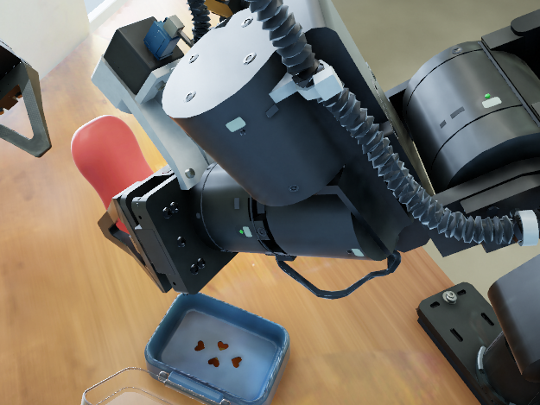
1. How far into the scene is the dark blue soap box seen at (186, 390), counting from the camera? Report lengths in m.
0.401
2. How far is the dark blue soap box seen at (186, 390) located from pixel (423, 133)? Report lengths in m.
0.309
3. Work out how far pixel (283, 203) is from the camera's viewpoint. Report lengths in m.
0.194
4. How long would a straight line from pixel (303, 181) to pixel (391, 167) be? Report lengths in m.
0.036
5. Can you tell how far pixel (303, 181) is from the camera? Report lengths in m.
0.184
